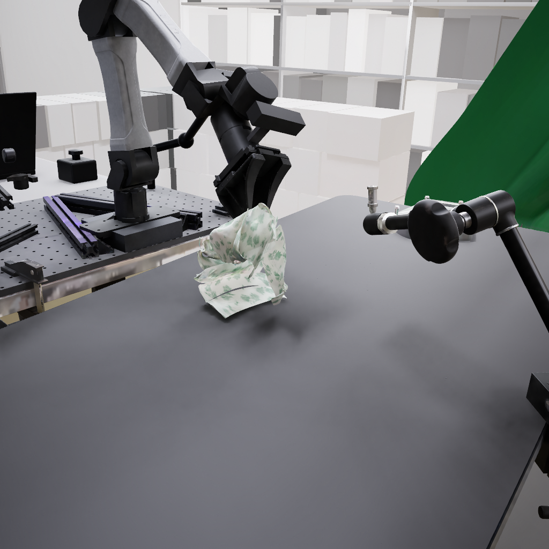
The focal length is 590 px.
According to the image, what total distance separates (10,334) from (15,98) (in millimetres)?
969

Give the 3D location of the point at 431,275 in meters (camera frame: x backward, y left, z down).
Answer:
(-1.086, -0.288, 0.002)

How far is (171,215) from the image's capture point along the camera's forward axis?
3.970ft

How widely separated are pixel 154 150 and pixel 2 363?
0.513 meters

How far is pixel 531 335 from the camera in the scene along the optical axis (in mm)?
879

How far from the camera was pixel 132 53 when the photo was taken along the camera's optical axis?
1.060 m

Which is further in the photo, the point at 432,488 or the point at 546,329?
the point at 546,329

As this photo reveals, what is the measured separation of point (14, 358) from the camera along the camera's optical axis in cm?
77.8

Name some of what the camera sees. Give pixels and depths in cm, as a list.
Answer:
- white cloth (235, 244): 84.6 cm
- emergency stop box (78, 168): 162.7 cm

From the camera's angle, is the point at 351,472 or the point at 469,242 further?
the point at 469,242

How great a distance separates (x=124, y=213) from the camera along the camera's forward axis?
1143mm

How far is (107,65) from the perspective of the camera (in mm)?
1054

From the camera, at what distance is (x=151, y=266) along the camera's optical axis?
1146mm

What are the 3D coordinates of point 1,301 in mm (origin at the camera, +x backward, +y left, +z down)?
(-930, 428, 42)

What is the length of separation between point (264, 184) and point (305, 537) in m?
0.548

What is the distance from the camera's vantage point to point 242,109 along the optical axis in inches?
35.28

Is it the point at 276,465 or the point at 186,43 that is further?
the point at 186,43

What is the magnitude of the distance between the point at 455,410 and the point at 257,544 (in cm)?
30.5
